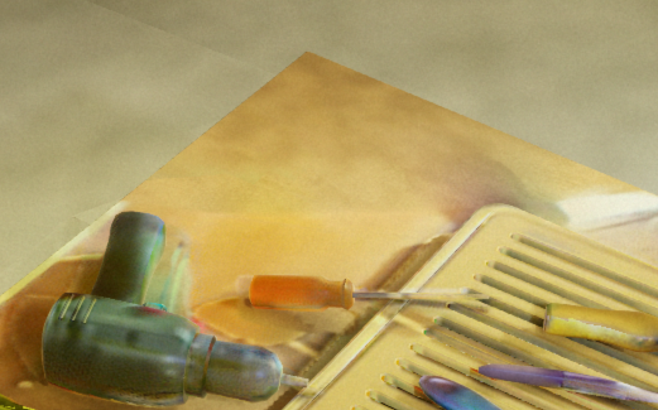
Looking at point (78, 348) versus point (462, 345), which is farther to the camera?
point (462, 345)

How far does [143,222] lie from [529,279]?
11.62 inches

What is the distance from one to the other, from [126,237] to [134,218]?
2.3cm

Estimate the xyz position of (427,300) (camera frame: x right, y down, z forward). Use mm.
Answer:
(73, 71, 1421)

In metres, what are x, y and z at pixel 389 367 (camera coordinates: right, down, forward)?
(0.043, 0.115, 1.357)

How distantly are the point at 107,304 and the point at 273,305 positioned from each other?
0.150 metres

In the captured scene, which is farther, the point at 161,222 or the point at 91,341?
the point at 161,222

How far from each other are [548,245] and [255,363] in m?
0.296

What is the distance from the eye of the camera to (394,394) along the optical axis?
4.377 ft

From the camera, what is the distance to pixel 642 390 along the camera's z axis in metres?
1.339

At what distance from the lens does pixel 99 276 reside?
1.384 meters

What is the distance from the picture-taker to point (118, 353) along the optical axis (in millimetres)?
1298

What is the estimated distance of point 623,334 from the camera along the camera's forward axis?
4.532ft

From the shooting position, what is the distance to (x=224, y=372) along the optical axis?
130.6 centimetres

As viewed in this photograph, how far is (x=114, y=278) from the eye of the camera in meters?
1.378

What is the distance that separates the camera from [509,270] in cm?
146.4
